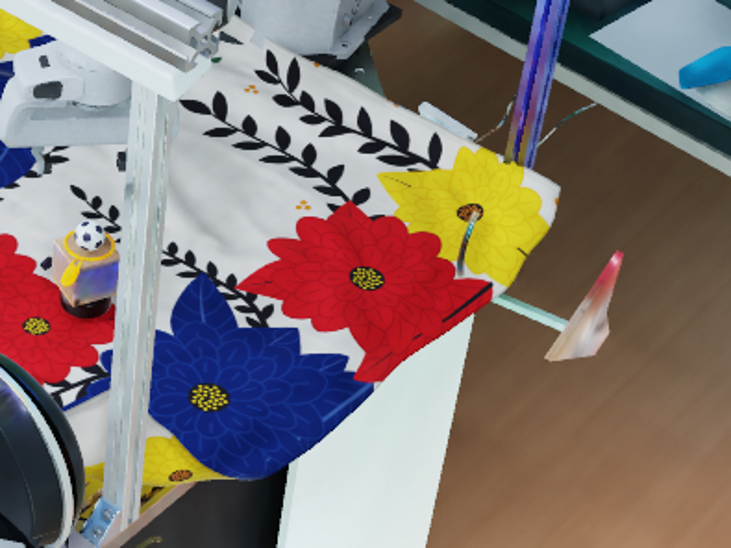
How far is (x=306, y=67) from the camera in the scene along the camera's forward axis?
10.214ft

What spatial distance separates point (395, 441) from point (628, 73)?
0.65m

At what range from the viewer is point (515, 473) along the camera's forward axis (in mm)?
3740

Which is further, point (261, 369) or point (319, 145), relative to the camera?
point (319, 145)

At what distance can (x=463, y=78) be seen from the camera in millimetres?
4573

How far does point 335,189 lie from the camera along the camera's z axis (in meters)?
3.01

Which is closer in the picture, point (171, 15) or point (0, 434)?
point (171, 15)

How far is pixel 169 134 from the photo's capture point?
2194 millimetres

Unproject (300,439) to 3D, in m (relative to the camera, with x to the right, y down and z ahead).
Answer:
(-0.074, 0.190, 2.688)

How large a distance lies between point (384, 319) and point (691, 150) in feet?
2.19

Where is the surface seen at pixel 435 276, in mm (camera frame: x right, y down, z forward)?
(87, 3, 2908)

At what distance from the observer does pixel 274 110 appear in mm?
3106

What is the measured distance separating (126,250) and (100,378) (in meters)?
0.43

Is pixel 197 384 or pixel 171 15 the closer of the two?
pixel 171 15

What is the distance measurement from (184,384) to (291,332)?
0.537 ft

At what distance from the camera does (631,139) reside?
14.726 ft

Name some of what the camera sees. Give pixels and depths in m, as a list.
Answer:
- desk lamp (726, 82): 3.295 m

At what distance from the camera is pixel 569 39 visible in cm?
336.2
